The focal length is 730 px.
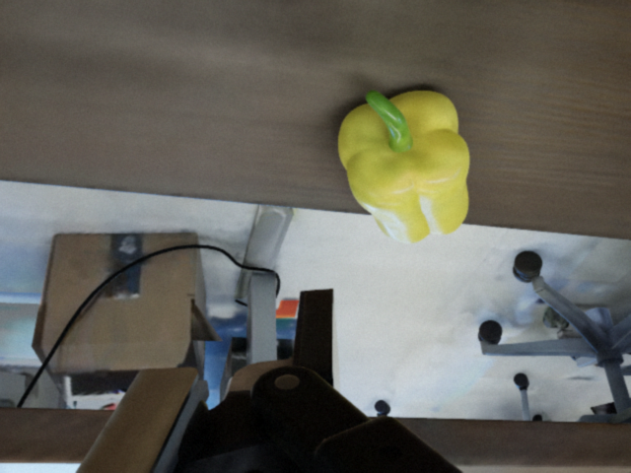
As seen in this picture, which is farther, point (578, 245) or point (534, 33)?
point (578, 245)

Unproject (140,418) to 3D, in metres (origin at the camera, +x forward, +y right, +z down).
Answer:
(0.104, -0.025, 0.026)

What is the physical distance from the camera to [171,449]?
10.2 centimetres

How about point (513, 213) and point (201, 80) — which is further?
point (513, 213)

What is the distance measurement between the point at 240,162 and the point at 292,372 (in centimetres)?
19.2

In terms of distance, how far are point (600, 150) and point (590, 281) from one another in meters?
1.759

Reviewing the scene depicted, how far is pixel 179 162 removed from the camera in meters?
0.299

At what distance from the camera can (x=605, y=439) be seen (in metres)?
0.246

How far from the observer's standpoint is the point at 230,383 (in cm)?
13.0

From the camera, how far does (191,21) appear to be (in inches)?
9.32

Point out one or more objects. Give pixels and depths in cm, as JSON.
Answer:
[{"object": "office chair", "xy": [592, 348], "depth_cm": 191.7}, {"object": "yellow bell pepper", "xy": [408, 176], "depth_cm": 25.0}]

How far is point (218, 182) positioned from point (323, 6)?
0.341ft

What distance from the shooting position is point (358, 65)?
0.258 meters

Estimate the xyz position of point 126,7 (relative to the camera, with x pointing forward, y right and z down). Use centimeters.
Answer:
(23.1, -6.0, -7.3)

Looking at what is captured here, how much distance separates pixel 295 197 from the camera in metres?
0.326

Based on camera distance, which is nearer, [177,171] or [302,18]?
[302,18]

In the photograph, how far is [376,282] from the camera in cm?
188.8

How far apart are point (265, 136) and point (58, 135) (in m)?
0.080
